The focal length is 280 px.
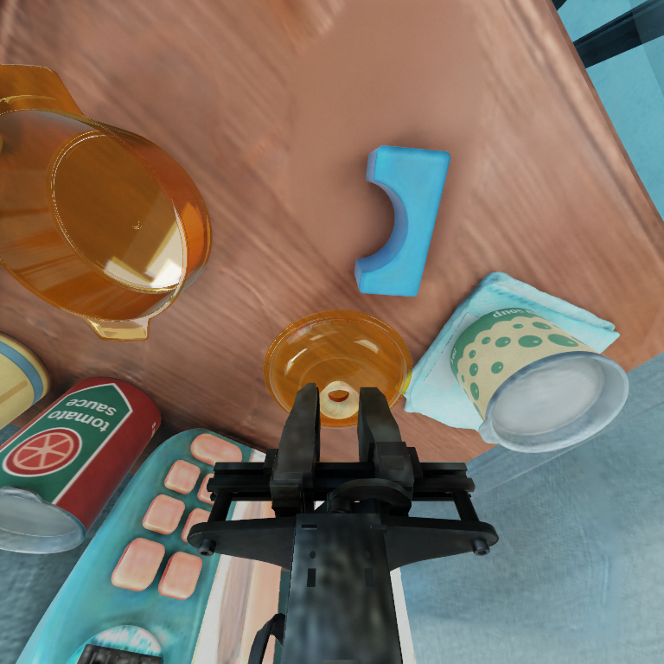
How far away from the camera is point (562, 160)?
142 millimetres

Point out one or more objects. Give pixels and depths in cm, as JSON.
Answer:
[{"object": "tomato sauce can", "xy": [104, 419], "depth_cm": 17.8}, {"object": "blue arch block", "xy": [396, 170], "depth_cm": 11.7}, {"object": "orange pot", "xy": [119, 249], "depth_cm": 15.8}]

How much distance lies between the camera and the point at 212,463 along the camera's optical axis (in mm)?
195

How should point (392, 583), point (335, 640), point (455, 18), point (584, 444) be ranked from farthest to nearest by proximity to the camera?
point (584, 444) > point (392, 583) > point (455, 18) > point (335, 640)

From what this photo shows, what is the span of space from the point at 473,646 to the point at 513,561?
9.8 centimetres

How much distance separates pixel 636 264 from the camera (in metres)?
0.168

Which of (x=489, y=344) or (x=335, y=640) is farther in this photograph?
(x=489, y=344)

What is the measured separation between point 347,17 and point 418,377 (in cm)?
19.2

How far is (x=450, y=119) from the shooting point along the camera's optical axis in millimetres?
133

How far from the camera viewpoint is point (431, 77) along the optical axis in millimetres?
125

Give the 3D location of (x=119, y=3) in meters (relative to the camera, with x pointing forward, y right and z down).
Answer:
(0.113, -0.086, -0.134)

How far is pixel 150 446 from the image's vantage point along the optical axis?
9.45 inches

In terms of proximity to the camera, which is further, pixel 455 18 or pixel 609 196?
pixel 609 196

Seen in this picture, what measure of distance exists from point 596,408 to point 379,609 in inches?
6.20

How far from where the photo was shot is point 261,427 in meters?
0.231

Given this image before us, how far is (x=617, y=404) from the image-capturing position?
14.2 cm

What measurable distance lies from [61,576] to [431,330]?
1.020ft

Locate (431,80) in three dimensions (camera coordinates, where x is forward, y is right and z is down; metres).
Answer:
(0.126, 0.045, -0.114)
